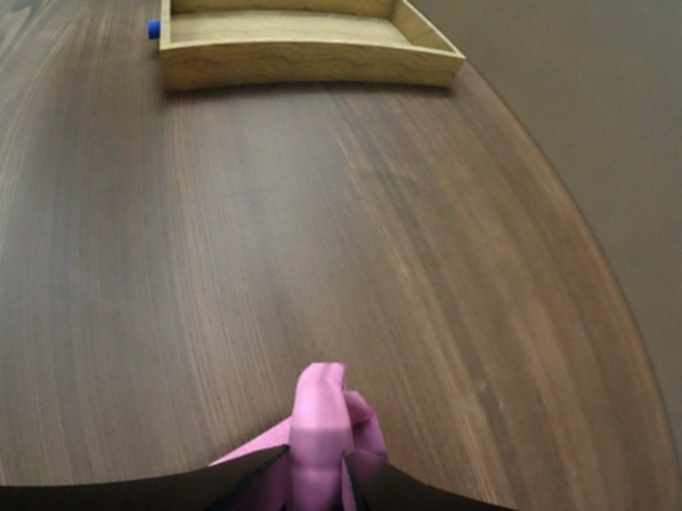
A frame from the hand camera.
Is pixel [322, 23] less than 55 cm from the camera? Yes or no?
yes
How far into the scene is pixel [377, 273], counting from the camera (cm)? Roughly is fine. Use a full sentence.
From where the picture was taken, pixel [377, 273] is about 22 cm away.
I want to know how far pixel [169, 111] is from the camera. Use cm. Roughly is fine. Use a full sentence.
Measured from the camera, pixel [169, 111] is 24 cm away.
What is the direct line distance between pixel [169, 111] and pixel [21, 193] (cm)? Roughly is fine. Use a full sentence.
Pixel [169, 111] and pixel [21, 193] sit about 13 cm from each other.
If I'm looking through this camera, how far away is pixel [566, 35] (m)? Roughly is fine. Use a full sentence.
From the lens, pixel [566, 35] is about 0.28 m away.
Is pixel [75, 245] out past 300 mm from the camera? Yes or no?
no
